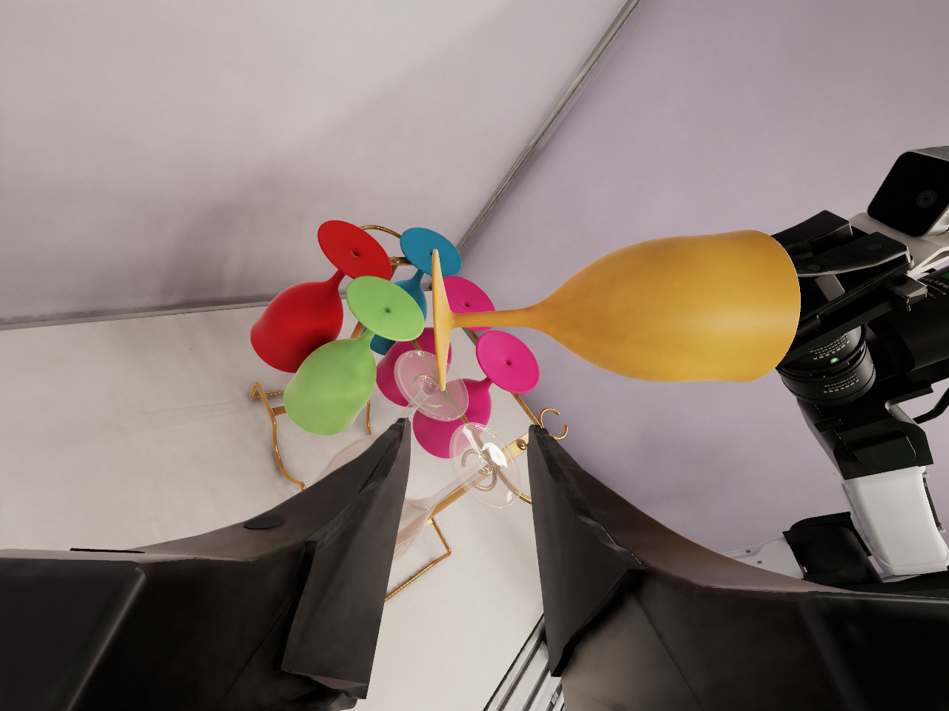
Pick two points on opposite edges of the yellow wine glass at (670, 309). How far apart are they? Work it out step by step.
Actual span ≈ 16.8 cm
Edge pixels: (433, 324), (800, 302)
Span in pixels = sqrt((800 - 433)^2 + (324 - 302)^2) = 368 px
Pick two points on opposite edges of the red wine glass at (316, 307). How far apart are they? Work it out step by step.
Actual span ≈ 18.2 cm
Edge pixels: (275, 368), (367, 232)
Span in pixels = sqrt((367 - 275)^2 + (368 - 232)^2) = 164 px
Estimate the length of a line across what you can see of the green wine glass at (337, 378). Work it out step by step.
Actual span ≈ 18.1 cm
Edge pixels: (304, 429), (399, 287)
Span in pixels = sqrt((399 - 304)^2 + (429 - 287)^2) = 171 px
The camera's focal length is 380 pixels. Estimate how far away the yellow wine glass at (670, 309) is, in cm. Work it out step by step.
Depth = focal length * actual span / span in pixels = 380 * 16.8 / 368 = 17.3 cm
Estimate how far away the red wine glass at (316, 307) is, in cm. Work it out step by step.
Depth = focal length * actual span / span in pixels = 380 * 18.2 / 164 = 42.2 cm
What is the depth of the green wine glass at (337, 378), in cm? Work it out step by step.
Depth = focal length * actual span / span in pixels = 380 * 18.1 / 171 = 40.2 cm
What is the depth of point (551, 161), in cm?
84.7
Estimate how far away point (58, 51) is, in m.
0.34
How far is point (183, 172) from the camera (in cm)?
47.7
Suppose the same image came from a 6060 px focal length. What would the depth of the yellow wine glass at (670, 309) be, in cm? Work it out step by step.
Depth = focal length * actual span / span in pixels = 6060 * 16.8 / 368 = 276.7 cm
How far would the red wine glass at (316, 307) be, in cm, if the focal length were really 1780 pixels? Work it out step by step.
Depth = focal length * actual span / span in pixels = 1780 * 18.2 / 164 = 197.5 cm
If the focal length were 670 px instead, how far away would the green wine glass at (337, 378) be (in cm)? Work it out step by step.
Depth = focal length * actual span / span in pixels = 670 * 18.1 / 171 = 70.9 cm
